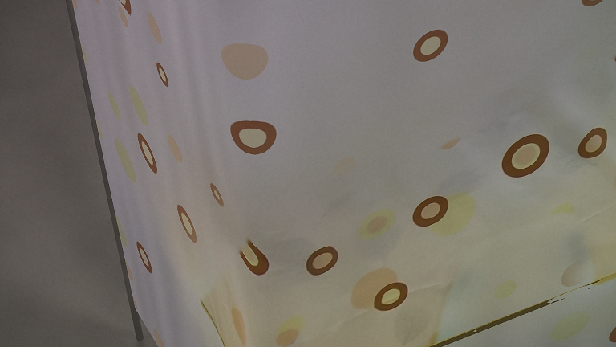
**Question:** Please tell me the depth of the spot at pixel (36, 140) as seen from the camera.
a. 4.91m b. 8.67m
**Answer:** a

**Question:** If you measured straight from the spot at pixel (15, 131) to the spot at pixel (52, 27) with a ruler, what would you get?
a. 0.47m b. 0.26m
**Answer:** a

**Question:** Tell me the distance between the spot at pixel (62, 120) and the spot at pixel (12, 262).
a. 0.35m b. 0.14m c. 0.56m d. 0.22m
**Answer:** c

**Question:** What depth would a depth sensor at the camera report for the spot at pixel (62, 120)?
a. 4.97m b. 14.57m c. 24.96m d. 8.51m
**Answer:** a

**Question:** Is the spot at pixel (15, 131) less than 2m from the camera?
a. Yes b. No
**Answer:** b

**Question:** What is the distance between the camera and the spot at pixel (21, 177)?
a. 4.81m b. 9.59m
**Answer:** a

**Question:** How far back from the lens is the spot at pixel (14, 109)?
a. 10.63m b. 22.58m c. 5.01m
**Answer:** c

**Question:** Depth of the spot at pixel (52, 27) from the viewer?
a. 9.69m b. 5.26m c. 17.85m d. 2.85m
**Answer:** b

